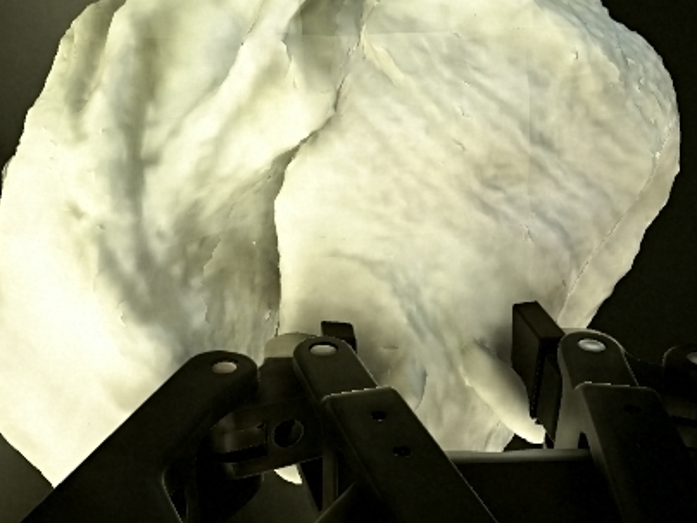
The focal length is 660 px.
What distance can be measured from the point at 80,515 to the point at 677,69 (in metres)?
0.257

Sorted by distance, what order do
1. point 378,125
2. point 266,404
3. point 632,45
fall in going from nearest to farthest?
1. point 266,404
2. point 378,125
3. point 632,45

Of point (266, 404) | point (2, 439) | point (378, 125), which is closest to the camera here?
point (266, 404)

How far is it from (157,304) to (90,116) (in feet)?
0.131

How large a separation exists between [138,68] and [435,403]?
9.5 centimetres

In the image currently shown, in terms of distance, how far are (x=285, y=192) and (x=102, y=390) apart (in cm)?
5.7

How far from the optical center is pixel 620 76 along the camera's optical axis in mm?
158

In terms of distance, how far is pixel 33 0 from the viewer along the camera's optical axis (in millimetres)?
230

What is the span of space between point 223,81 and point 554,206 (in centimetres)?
8.0

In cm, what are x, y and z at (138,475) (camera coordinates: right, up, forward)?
(-2.9, -3.0, 9.0)

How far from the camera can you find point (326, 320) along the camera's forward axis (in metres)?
0.143

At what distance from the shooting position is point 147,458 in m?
0.094

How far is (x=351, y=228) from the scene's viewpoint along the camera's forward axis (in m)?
0.143

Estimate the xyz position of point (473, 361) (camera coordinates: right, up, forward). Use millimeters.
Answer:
(28, -22, 148)

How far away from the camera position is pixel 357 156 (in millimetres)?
143

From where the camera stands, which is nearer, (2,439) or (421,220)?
(421,220)

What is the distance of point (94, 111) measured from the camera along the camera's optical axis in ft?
0.426

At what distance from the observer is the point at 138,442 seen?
9.7cm

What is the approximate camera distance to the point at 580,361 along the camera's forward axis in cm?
12.5

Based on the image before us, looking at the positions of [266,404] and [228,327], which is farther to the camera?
[228,327]

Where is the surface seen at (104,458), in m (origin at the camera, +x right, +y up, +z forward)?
(-0.035, -0.028, 0.094)

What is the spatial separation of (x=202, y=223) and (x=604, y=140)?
0.096 metres

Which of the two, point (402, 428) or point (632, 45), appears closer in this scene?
point (402, 428)
